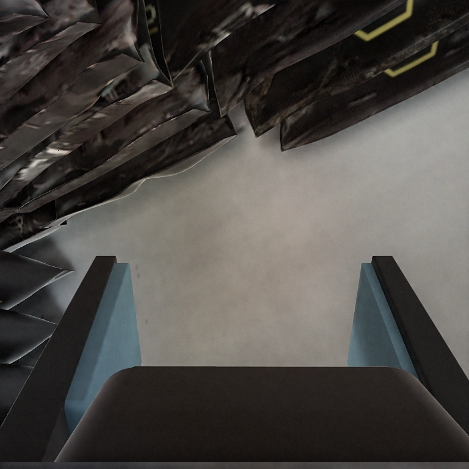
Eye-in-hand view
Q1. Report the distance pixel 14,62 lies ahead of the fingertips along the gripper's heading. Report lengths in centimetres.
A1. 8.5

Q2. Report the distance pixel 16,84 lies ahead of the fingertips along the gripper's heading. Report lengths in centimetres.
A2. 9.4

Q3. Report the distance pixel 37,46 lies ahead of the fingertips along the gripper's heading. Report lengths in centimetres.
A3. 8.5

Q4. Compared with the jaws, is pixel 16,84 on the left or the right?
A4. left

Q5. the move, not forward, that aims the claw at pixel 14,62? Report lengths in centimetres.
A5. left: 7.4, up: 3.6

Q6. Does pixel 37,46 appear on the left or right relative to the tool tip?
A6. left

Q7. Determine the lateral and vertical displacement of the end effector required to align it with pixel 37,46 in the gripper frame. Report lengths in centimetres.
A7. left: 6.5, up: 4.1

